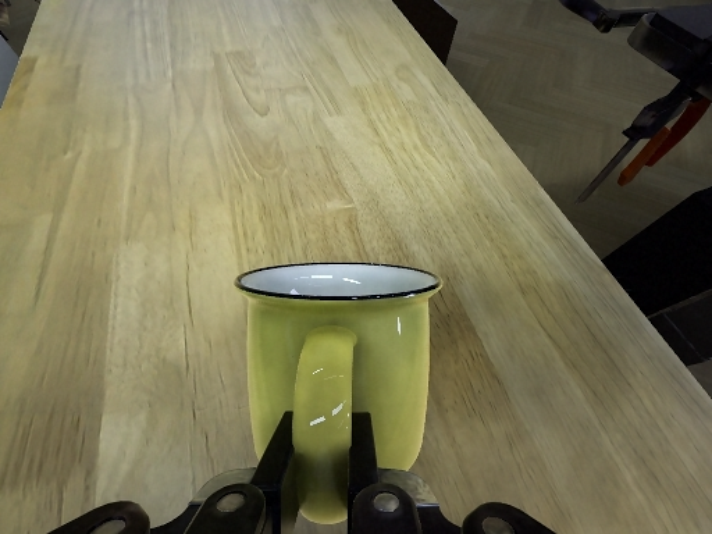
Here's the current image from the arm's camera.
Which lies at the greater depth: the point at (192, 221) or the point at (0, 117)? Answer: The point at (0, 117)
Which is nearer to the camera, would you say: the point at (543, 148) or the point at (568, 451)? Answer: The point at (568, 451)
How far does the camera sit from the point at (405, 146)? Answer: Roughly 335 millimeters
